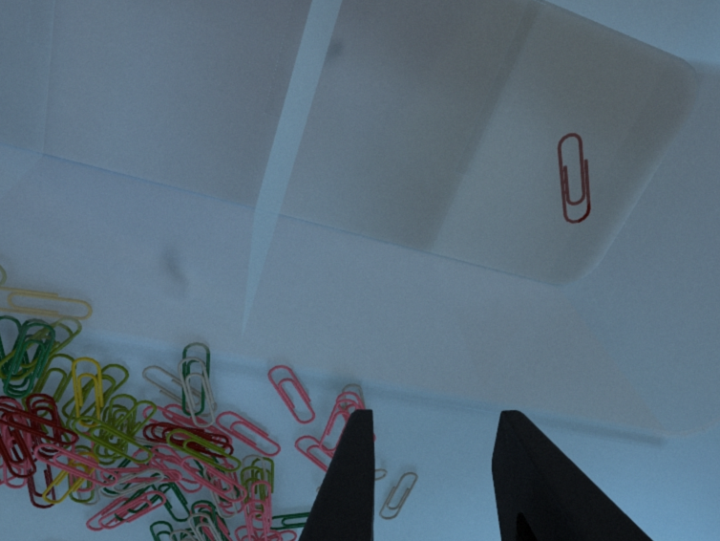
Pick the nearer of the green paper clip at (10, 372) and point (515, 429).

point (515, 429)

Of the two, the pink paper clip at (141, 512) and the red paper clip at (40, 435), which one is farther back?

pink paper clip

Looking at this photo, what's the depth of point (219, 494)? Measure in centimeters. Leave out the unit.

19.5

